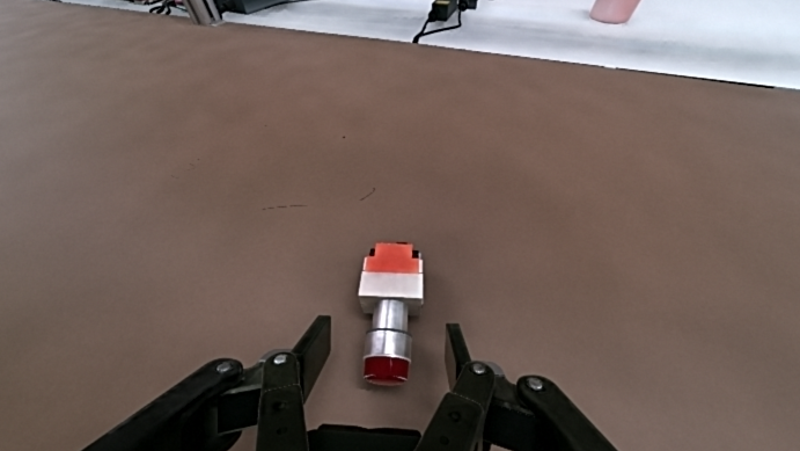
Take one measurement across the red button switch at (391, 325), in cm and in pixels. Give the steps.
Actual size ≈ 7.8 cm
Edge pixels: (391, 243), (391, 384)
Size in the image = 384 - 243 = 141 px
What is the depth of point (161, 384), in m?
0.161
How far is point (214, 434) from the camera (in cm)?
9.5
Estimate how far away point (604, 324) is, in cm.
18.1
